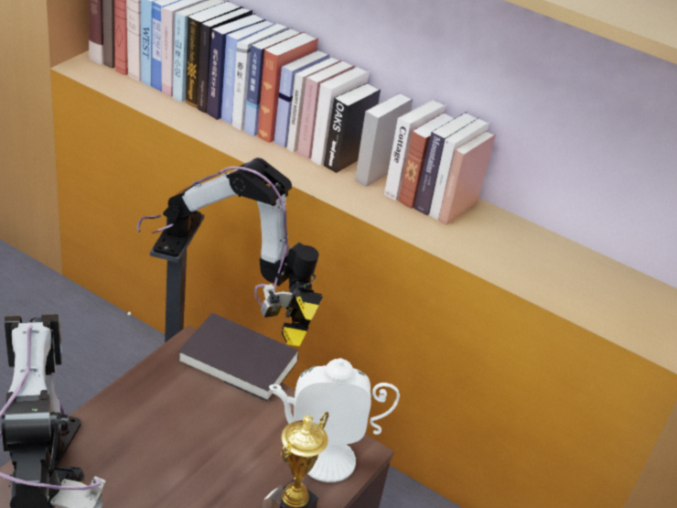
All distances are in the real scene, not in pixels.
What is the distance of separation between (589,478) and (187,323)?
1.332 meters

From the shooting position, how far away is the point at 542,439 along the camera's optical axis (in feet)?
8.462

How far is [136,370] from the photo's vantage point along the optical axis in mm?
2297

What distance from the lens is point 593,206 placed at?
2.512 metres

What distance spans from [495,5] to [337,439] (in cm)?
109.4

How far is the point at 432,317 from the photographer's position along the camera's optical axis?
8.464 feet

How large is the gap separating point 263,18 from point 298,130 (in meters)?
0.351

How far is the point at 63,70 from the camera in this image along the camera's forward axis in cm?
293.7

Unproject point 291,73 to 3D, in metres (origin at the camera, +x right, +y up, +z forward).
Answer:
(-0.124, 0.473, 2.620)

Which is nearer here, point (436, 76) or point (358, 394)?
point (358, 394)

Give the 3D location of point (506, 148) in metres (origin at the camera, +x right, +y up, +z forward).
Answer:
(0.431, 0.270, 2.570)

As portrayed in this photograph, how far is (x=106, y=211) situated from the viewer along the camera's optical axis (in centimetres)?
312.4

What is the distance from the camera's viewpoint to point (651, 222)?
2.445 m

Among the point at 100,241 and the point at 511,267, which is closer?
the point at 511,267

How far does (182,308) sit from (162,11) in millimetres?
833

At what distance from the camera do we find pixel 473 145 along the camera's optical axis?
8.151 ft
